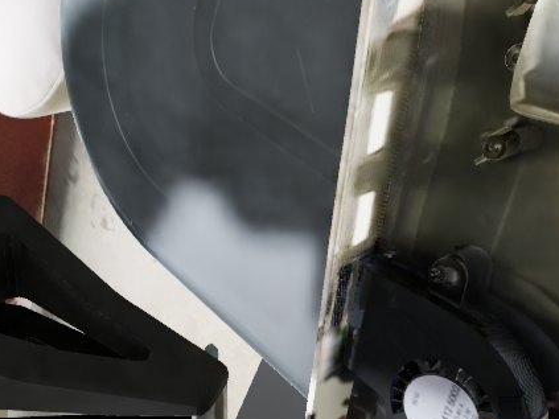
Find the distance between pixel <115, 135> and the camera. Reply in plain English.
Answer:
Maybe 26.8 cm.
Find the distance between pixel <194, 114> and the camera. Reply in plain English.
Answer:
Maybe 23.8 cm.
Find the distance between pixel <382, 346> and the camera. Reply in plain English.
Answer:
Maybe 19.0 cm.
Find the distance between pixel <57, 53> and the camera. Reply in plain English.
Answer:
Maybe 81.0 cm.
Find the distance between pixel <142, 413> and the camera. Reply in plain English.
Answer:
Maybe 12.6 cm.
